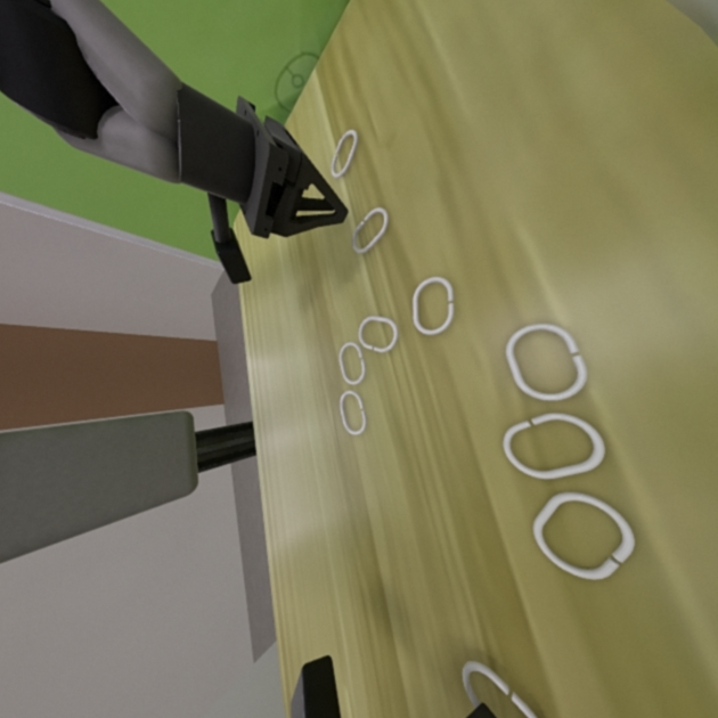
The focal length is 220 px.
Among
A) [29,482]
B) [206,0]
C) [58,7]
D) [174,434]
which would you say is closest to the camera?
[58,7]

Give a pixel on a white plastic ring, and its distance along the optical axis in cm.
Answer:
[597,450], 13.7 cm

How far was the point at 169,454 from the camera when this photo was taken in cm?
40.9

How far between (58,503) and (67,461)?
0.186 ft

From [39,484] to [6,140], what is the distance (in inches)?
21.51

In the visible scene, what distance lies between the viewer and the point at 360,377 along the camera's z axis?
0.26 metres

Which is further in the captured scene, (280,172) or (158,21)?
(158,21)

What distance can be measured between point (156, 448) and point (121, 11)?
2.039 feet

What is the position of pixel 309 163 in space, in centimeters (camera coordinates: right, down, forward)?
(-4.0, -15.7, 17.3)

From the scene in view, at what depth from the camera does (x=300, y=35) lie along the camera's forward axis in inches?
12.54

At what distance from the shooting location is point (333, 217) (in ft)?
0.77

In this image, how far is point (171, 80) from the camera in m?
0.13

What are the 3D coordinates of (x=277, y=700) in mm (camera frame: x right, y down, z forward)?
(-156, 648, 408)

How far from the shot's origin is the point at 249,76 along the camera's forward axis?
0.34 meters

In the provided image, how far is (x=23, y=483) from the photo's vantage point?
0.960 feet

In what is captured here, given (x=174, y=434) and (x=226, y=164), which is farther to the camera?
(x=174, y=434)

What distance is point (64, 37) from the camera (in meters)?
0.11

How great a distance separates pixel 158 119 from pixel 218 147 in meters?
0.03
